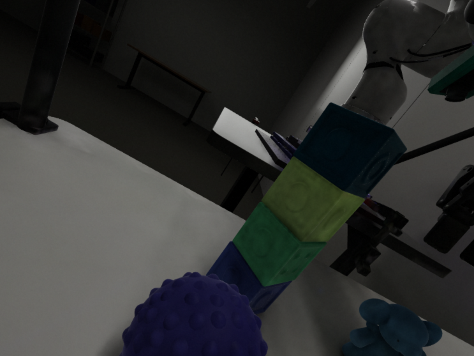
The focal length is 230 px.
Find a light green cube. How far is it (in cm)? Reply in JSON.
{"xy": [312, 218], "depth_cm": 18.6}
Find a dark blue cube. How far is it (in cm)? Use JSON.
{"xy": [353, 163], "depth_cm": 17.3}
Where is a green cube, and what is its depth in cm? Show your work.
Pixel: (267, 243)
Endpoints: (242, 226), (303, 270)
Size in the image = √((303 − 242)² + (270 − 226)²) = 75 px
Physical size ≈ 7.3 cm
Depth = focal length × physical size ÷ size in the image = 230 × 7.3 ÷ 75 = 22.4 cm
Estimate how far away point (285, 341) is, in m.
0.24
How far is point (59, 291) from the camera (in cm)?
16.8
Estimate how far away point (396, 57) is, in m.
0.51
